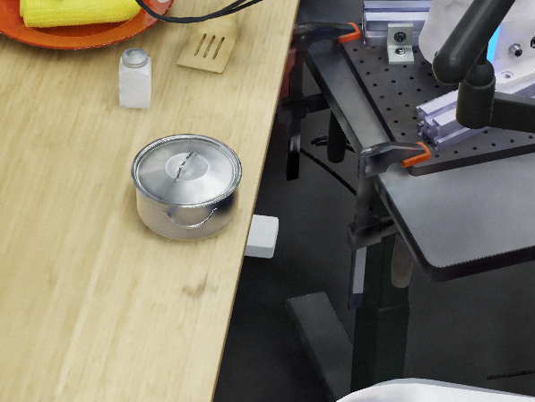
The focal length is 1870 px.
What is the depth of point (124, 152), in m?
2.169
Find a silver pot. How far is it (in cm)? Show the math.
Pixel: (188, 224)
Edges: (140, 217), (238, 204)
Size in the image = √((238 - 140)² + (217 - 204)²) = 99 px
Physical size ≈ 10.8 cm
Distance = focal length × physical size / size in the image = 1870 × 10.8 / 99 = 204.0 cm
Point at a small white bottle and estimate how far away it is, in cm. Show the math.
Pixel: (141, 73)
Edges: (134, 47), (134, 107)
Size in the image = 107 - 47 = 60 px
Physical size ≈ 7.4 cm
Distance = focal length × physical size / size in the image = 1870 × 7.4 / 60 = 230.6 cm
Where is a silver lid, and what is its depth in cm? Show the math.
Pixel: (171, 166)
Edges: (130, 170), (241, 170)
Size in the image = 241 - 130 = 111 px
Physical size ≈ 12.2 cm
Distance = focal length × physical size / size in the image = 1870 × 12.2 / 111 = 205.5 cm
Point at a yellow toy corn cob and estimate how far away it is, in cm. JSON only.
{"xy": [60, 9], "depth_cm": 231.8}
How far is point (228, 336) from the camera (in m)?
3.073
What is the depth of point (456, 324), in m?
3.114
